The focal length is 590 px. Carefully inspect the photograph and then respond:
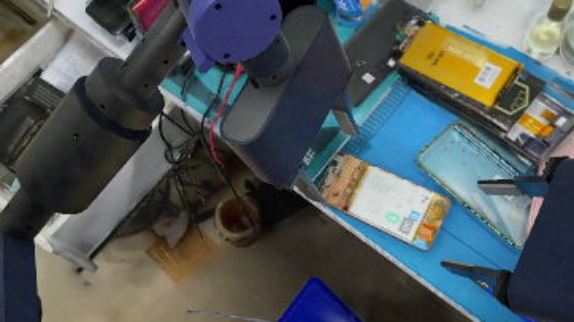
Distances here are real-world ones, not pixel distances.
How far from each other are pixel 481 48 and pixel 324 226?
783 mm

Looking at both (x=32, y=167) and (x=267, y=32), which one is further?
(x=32, y=167)

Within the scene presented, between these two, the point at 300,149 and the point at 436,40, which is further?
the point at 436,40

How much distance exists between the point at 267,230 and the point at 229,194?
0.461ft

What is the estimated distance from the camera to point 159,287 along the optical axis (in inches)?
56.48

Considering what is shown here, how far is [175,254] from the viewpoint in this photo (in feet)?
4.801

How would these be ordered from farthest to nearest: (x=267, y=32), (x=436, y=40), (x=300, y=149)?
(x=436, y=40), (x=300, y=149), (x=267, y=32)

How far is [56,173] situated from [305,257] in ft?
3.380

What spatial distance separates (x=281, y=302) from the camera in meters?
1.395

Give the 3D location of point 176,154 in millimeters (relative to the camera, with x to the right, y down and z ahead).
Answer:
(-188, -11, 995)

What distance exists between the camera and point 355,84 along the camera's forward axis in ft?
2.509

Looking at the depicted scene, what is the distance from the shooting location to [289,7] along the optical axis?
2.292 feet

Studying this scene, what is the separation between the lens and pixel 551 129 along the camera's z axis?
2.329 feet

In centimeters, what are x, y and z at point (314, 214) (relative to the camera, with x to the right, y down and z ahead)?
(6.8, 13.3, 146.9)

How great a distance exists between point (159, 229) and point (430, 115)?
0.928 m

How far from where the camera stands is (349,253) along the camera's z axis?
142.5 cm

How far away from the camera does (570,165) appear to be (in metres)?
0.559
